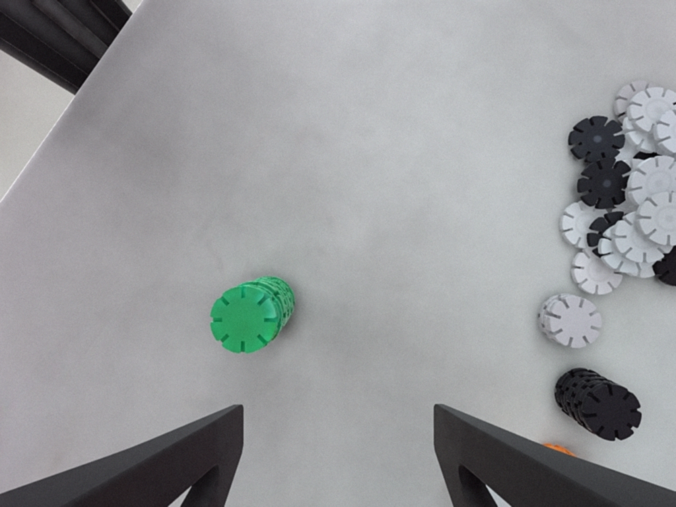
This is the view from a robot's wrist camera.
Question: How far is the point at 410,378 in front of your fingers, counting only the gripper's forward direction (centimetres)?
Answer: 8.3 centimetres

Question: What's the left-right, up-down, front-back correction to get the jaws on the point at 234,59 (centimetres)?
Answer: 7.2 centimetres left, 18.7 centimetres up, 8.9 centimetres forward

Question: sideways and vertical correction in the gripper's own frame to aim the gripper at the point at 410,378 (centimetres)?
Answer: 4.8 centimetres right, 3.0 centimetres down

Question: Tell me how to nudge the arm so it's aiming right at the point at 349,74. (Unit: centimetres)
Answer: 0.8 centimetres right, 17.6 centimetres up

